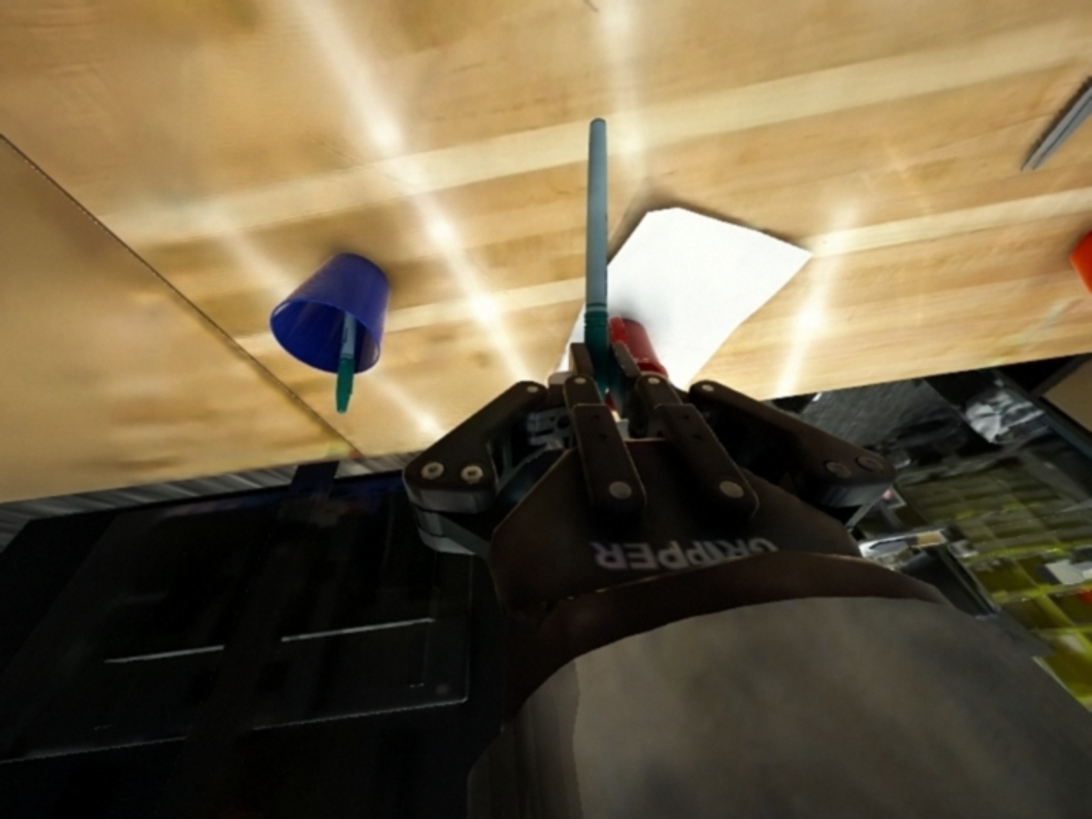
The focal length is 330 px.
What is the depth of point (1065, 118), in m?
0.276
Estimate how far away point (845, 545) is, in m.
0.071
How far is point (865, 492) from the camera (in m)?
0.084
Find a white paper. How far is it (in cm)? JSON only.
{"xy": [659, 273], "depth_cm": 35.7}
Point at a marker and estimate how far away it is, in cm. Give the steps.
Position in the image: (600, 222)
Endpoints: (596, 118), (596, 311)
Span in pixels = 311 - 118 = 193 px
Actual span: about 8.9 cm
Depth = focal length * actual span / span in pixels = 330 * 8.9 / 193 = 15.2 cm
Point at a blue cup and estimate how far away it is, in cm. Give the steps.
Position in the image: (313, 316)
Endpoints: (300, 360), (385, 275)
Span in pixels = sqrt((385 - 300)^2 + (360 - 275)^2) = 120 px
Actual span: about 11.4 cm
Depth = focal length * actual span / span in pixels = 330 * 11.4 / 120 = 31.4 cm
